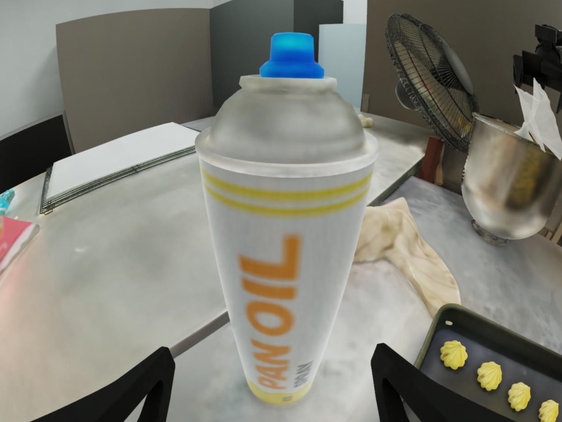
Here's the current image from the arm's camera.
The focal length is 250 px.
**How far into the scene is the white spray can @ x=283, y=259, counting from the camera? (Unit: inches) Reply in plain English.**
It's roughly 3.1 inches from the lens.

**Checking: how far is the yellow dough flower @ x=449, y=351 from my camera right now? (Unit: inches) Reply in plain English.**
7.7 inches from the camera.

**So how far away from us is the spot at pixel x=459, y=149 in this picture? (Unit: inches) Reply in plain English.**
I'd estimate 23.2 inches.

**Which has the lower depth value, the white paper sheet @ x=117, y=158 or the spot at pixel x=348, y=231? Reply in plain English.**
That's the spot at pixel x=348, y=231.

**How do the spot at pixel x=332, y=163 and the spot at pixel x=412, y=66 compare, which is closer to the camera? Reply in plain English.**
the spot at pixel x=332, y=163

